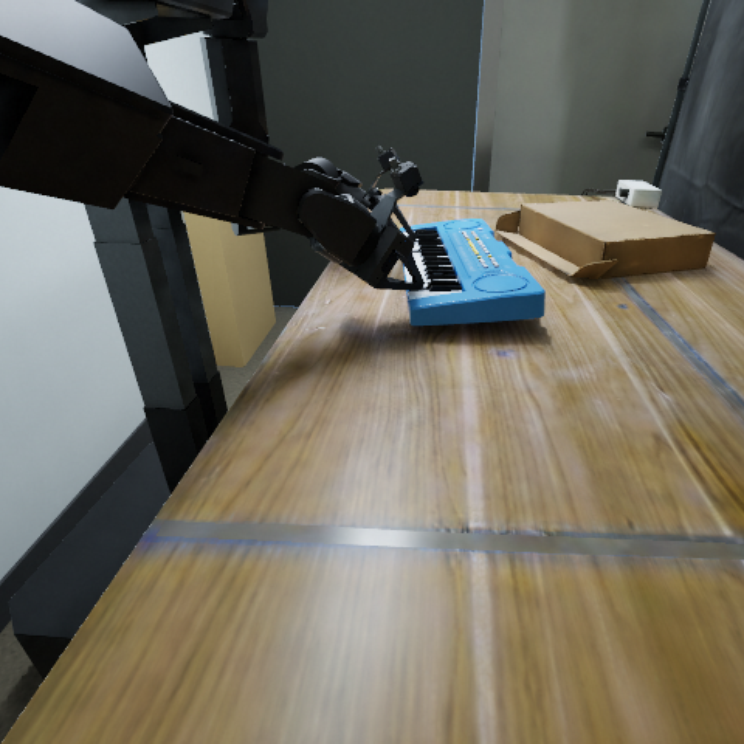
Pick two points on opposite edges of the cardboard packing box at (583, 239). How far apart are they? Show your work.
Physical size ≈ 34.5 cm
Edge pixels: (508, 239), (714, 239)
Apparent size = 714 − 508 = 206 px
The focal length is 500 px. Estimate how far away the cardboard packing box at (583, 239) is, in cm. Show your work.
Depth = focal length × physical size / apparent size = 500 × 34.5 / 206 = 83.7 cm
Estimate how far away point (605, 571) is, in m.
0.312
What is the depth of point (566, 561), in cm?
31.7
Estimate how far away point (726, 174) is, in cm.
109.7
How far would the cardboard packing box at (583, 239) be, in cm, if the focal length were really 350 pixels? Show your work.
Depth = focal length × physical size / apparent size = 350 × 34.5 / 206 = 58.6 cm
